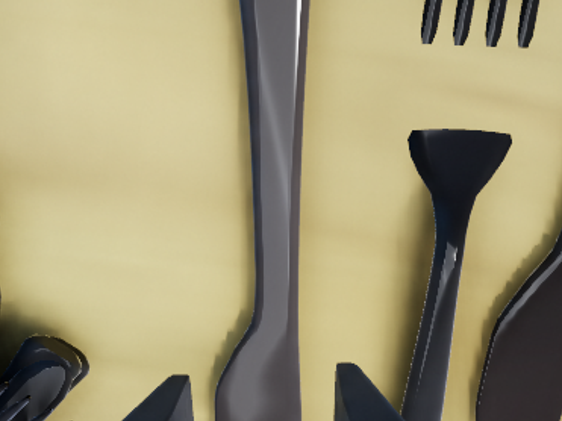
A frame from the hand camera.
> Does the end effector need a leftward or rightward shift to align with the surface at x=367, y=82?
Right.
> Does the end effector need a leftward or rightward shift to align with the surface at x=497, y=129?
Right.
> How far does the camera sit from the dark knife @ x=255, y=392?
18.9cm.
> Give me the side offset to the dark knife @ x=255, y=392, measured from the fingertips.
0.4cm left.
> Distance from the jaw tips to the surface at x=497, y=129 along the approach axis?
5.2cm.
